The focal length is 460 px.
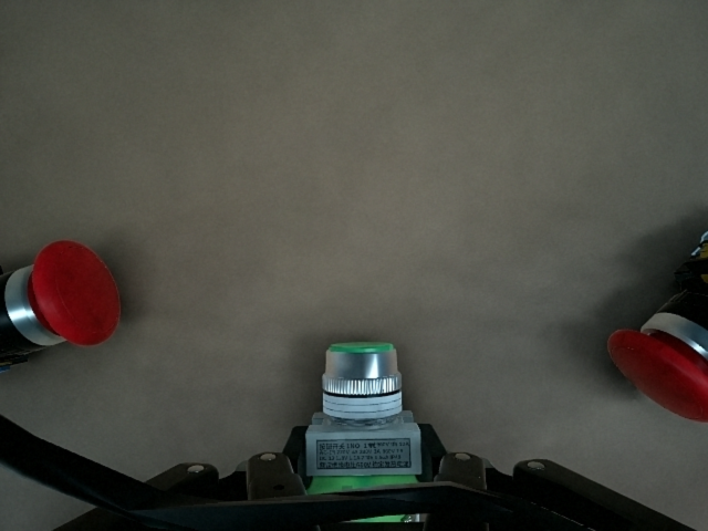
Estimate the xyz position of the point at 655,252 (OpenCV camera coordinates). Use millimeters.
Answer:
(120, -5, 184)

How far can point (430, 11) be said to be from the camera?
190 mm

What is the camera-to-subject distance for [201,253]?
186 mm

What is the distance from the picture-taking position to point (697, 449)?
7.08 inches

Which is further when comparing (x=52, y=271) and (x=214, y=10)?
(x=214, y=10)

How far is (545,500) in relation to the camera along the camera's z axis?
0.116 m

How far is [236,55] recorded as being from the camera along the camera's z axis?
0.190 metres

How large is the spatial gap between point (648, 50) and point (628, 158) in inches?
1.81

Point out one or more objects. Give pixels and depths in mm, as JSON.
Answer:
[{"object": "red button", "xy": [73, 283], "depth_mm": 156}]

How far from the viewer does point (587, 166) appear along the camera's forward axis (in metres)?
0.186

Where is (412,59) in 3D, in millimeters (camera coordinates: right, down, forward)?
(24, -85, 189)

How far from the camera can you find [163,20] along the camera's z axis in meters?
0.191

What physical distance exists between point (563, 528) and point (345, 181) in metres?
0.141

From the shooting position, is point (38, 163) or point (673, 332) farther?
point (38, 163)

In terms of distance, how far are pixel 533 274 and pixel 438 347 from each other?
0.048 meters

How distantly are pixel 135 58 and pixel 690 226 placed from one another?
236mm

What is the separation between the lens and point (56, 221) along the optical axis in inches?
7.36

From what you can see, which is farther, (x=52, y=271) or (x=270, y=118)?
(x=270, y=118)
